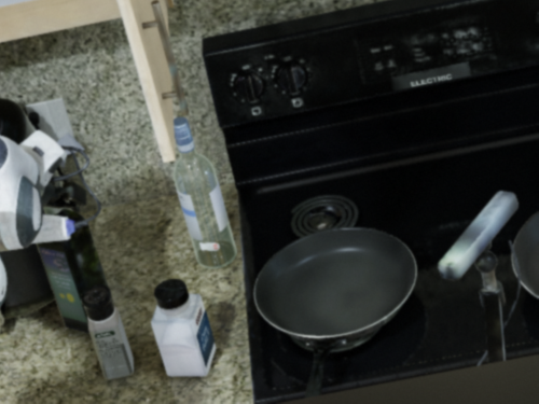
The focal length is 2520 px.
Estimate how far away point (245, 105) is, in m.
4.419
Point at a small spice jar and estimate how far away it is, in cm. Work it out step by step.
Location: (106, 332)
Opposite edges: (90, 337), (123, 326)
Apparent size = √((123 − 90)² + (337 − 326)²) = 35 px
Actual size ≈ 6.0 cm
Distance = focal length × actual size / apparent size = 2520 × 6.0 / 35 = 432.0 cm
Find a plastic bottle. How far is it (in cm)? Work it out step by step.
Location: (189, 320)
Opposite edges: (154, 337), (209, 321)
Apparent size = √((209 − 154)² + (337 − 321)²) = 57 px
Actual size ≈ 10.1 cm
Distance = focal length × actual size / apparent size = 2520 × 10.1 / 57 = 446.5 cm
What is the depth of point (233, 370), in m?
4.246
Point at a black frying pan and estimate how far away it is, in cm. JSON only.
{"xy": [371, 289], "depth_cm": 422.4}
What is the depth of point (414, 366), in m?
4.071
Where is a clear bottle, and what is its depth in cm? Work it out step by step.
Location: (212, 222)
Opposite edges: (179, 198), (219, 186)
Apparent size = √((219 − 179)² + (198 − 186)²) = 42 px
Actual size ≈ 7.4 cm
Distance = focal length × actual size / apparent size = 2520 × 7.4 / 42 = 444.0 cm
